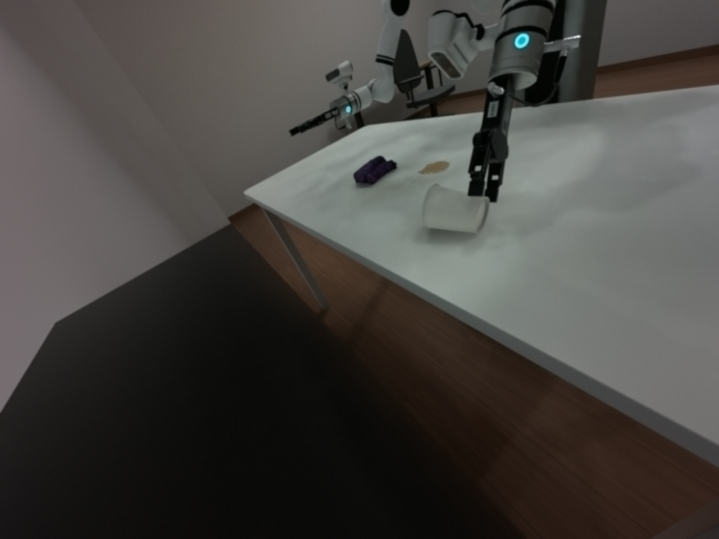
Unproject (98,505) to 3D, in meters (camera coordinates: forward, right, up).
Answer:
(1.082, -1.048, -0.947)

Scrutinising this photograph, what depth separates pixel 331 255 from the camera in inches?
77.46

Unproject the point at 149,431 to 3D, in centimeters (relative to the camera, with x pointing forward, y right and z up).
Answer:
(128.4, -99.7, -77.0)

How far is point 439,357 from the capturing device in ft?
3.54

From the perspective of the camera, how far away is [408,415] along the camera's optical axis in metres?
0.95

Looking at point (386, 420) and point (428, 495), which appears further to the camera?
point (386, 420)

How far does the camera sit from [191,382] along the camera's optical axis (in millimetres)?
1445

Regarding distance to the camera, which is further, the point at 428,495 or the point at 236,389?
the point at 236,389

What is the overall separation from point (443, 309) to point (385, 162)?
51.1 centimetres

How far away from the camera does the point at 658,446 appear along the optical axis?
2.272 feet

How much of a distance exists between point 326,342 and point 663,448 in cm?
114.4

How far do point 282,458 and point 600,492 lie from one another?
93.7cm

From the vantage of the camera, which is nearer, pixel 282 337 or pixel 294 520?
pixel 294 520

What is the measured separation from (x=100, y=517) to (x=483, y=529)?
1390mm

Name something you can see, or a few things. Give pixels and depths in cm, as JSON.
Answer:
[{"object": "white cup", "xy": [435, 209], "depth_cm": 40.0}]

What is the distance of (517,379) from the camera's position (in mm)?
923

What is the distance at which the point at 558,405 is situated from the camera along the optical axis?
0.83m

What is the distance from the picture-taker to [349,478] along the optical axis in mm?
865
